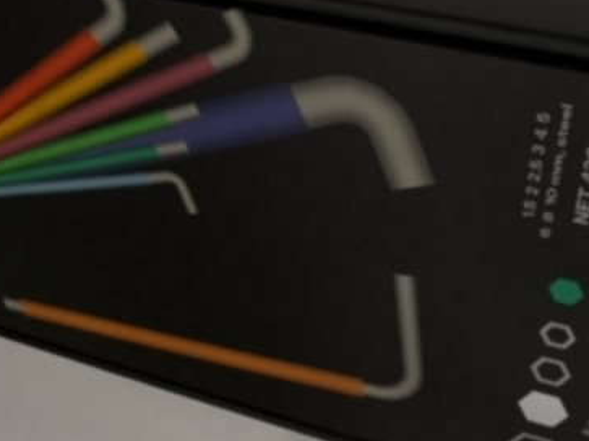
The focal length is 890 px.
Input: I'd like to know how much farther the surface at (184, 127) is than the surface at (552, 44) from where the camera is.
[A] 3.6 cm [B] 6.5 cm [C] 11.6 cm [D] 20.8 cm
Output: A
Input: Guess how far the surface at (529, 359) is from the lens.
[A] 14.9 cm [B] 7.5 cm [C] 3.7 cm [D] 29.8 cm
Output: A
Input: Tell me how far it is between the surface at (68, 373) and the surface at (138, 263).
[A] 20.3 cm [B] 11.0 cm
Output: B
